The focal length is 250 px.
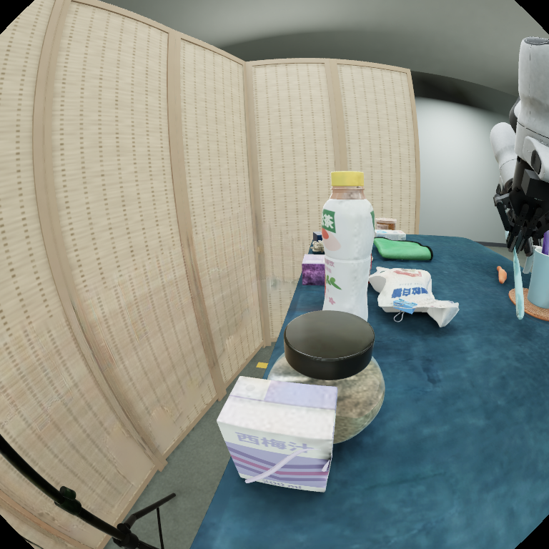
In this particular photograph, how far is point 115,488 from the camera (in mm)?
507

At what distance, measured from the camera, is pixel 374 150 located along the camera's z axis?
1197 millimetres

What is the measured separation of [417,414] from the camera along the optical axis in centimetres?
18.8

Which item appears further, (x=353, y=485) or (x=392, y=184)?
(x=392, y=184)

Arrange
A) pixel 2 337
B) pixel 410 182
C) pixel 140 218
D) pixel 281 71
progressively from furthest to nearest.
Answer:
pixel 410 182 → pixel 281 71 → pixel 140 218 → pixel 2 337

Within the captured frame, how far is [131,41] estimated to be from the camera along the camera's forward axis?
0.490 metres

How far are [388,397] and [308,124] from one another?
1323mm

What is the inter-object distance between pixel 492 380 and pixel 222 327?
3.642 feet

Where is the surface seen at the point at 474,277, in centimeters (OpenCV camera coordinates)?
(48.2, 0.8, 47.3)

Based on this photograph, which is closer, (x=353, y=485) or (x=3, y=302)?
(x=353, y=485)

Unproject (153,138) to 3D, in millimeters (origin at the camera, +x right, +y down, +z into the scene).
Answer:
(-416, -467, 705)

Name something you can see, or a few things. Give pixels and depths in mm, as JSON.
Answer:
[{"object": "light stand", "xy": [153, 507], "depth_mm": 423}, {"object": "light blue toothbrush", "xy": [520, 311], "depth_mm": 236}, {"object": "white drink bottle", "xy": [353, 256], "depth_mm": 276}, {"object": "white food bag", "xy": [388, 280], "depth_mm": 382}, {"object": "green towel", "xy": [390, 252], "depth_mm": 622}]

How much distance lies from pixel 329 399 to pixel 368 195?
1.358 meters

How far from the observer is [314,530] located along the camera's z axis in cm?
10.4

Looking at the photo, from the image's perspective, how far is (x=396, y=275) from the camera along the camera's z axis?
0.382 metres

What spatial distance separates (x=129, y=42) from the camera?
0.487 m

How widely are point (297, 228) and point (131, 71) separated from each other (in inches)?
43.16

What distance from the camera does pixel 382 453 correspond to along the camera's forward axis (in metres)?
0.158
